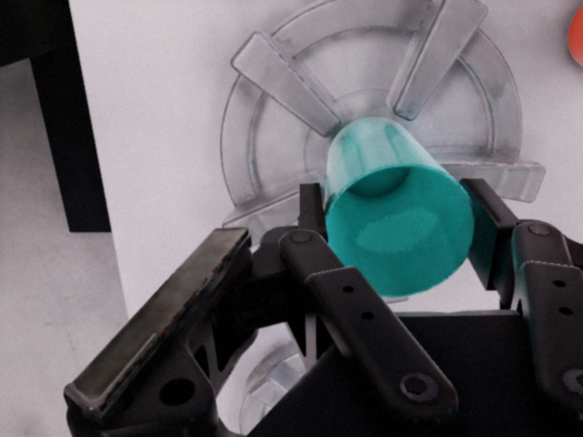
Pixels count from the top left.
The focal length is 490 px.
closest to cam between point (158, 165) and point (262, 299)? Answer in a sentence.
=> Pretty sure it's point (262, 299).
Point (403, 74) or point (192, 350), which one's closer? Answer in a sentence.
=> That's point (192, 350).
Could you check which is nearer to the camera, point (192, 378) or point (214, 27)? Answer in a sentence.
=> Point (192, 378) is closest.
Is point (382, 214) nearer than 0.5 metres to the camera or not? Reply YES or NO.
=> YES.
